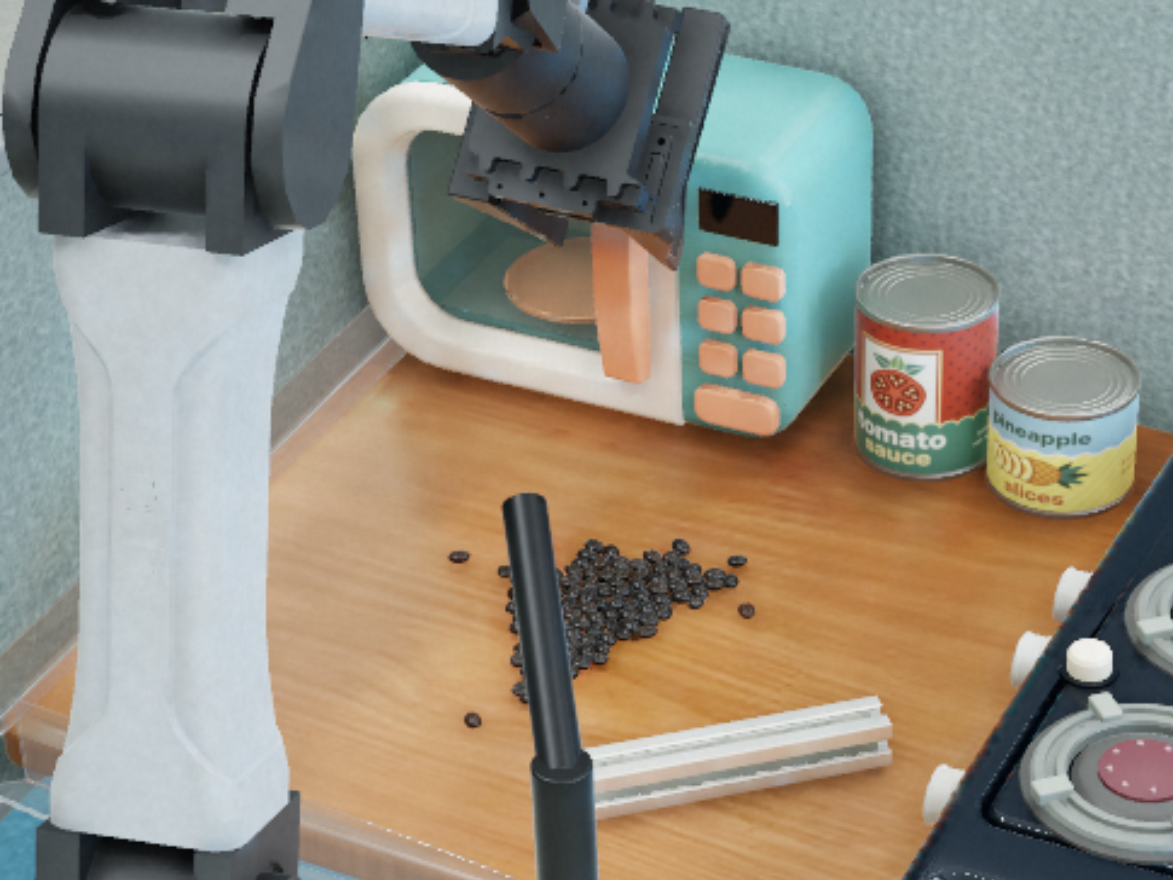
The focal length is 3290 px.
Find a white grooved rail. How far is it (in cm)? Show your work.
Pixel: (702, 765)
Edges: (734, 723), (747, 790)
Size in the image = sqrt((747 - 734)^2 + (790 - 723)^2) = 68 px
Real size ≈ 2.7 cm
Distance from the camera = focal length * real size / size in the image = 3290 * 2.7 / 68 = 130.6 cm
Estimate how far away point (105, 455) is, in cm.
101.4
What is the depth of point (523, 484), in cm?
151.4
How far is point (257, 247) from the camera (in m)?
0.993
